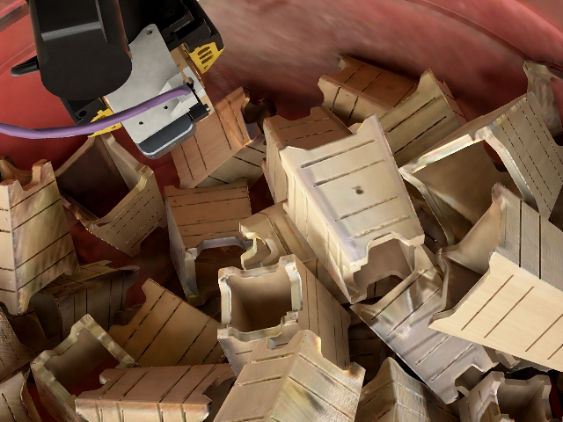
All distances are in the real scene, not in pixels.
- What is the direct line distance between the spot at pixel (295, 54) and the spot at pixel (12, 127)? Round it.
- 0.45 m
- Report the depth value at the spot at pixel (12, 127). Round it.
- 0.82 m
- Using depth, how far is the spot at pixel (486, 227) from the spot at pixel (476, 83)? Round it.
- 0.27 m
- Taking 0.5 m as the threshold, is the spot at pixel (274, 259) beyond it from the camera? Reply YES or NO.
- YES
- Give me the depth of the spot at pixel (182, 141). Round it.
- 0.93 m
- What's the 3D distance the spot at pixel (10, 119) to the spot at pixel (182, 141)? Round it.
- 0.28 m
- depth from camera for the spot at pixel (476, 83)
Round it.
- 1.17 m
